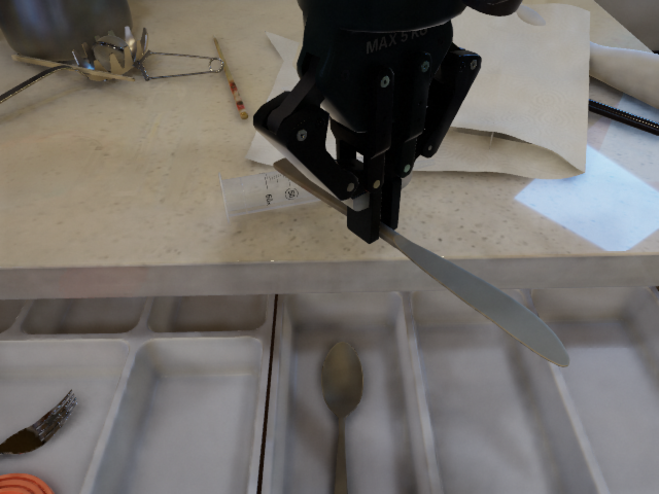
I'm trying to tell which is farther from the camera, the pasta server at (x=116, y=68) or the spoon at (x=348, y=392). Answer in a sentence.
As for the pasta server at (x=116, y=68) and the spoon at (x=348, y=392), the farther away is the pasta server.
Estimate the distance from the camera to the spot at (x=80, y=341). In centimetres, please. Round it. Answer in a sentence.
In this image, the depth of the spot at (x=80, y=341) is roughly 45 cm.
Is the silver fork at (x=29, y=434) at less than 20 cm from the camera? True or false?
false
Need depth of the spot at (x=559, y=74) from the camera. In centimetres, please. Round it. Answer in a sentence.
Measured from the camera, the spot at (x=559, y=74) is 51 cm away.
